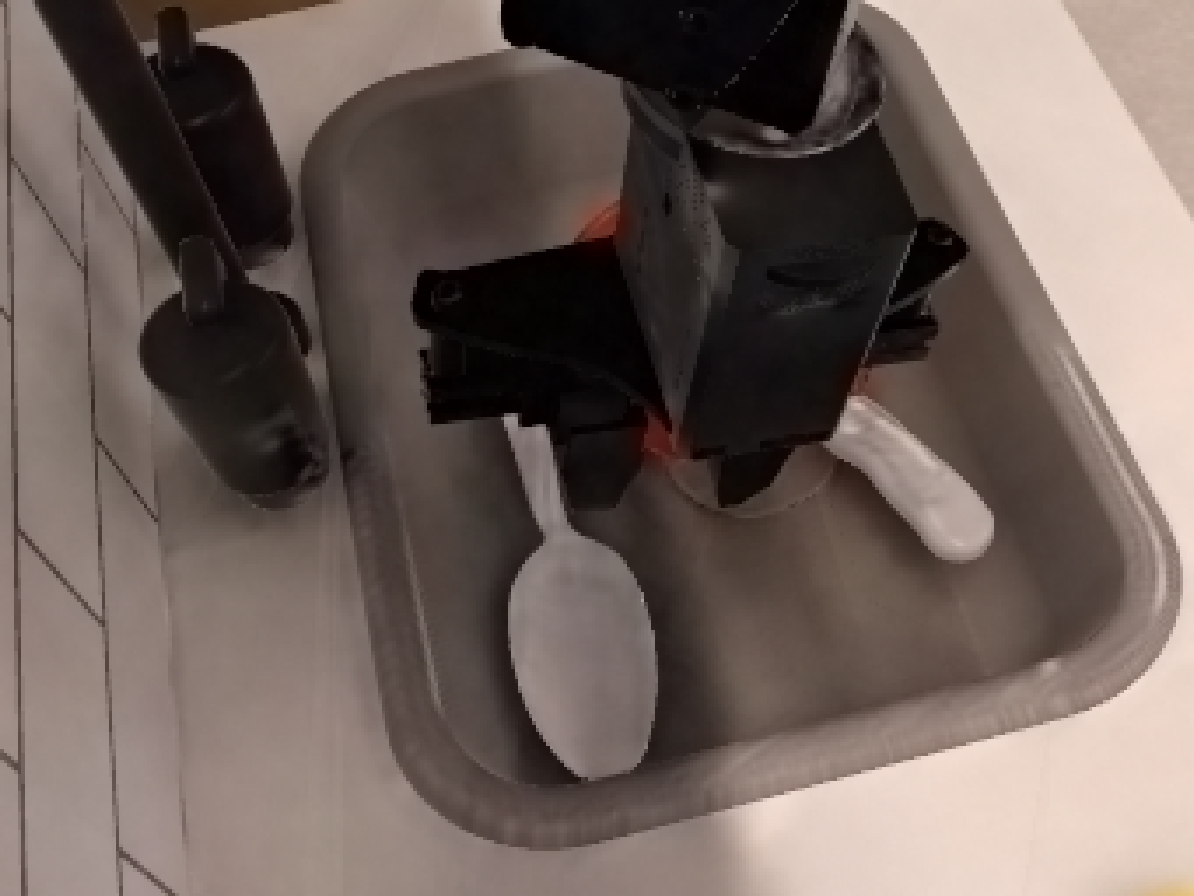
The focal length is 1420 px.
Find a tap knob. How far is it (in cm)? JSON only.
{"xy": [222, 407], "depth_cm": 29.7}
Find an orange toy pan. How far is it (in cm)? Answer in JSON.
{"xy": [919, 495], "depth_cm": 33.8}
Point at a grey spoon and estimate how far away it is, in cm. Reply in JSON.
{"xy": [554, 645], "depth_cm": 36.3}
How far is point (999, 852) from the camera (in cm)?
28.7
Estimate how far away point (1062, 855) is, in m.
0.286
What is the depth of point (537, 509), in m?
0.374
